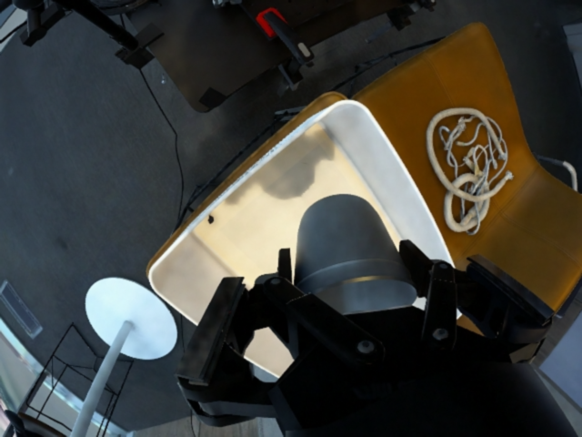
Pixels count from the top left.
Say which is nearer to the lens: the white cord seen at (475, 149) or point (188, 261).
Answer:
Point (188, 261).
What's the distance from my viewpoint to the thick white rope seen at (464, 224)?
Answer:
Maybe 45.8 cm.
What distance separates point (185, 54) from the camera?
Answer:
It's roughly 29.2 cm from the lens.
Say how far the thick white rope seen at (464, 224) is from the white cord seen at (475, 149).
Answer:
About 15.8 cm apart.
Determine whether point (216, 293) or the round table seen at (116, 307) is closer to the camera.
Answer:
Looks like point (216, 293).
Checking: how far is point (350, 287) from my camera right now?
Answer:
It's 18.7 cm away.
Work out how far point (154, 310) is from the camera's viewpoint.
Answer:
Roughly 118.0 cm.
What's the distance from my viewpoint to point (331, 189)?
Answer:
The depth is 40.5 cm.
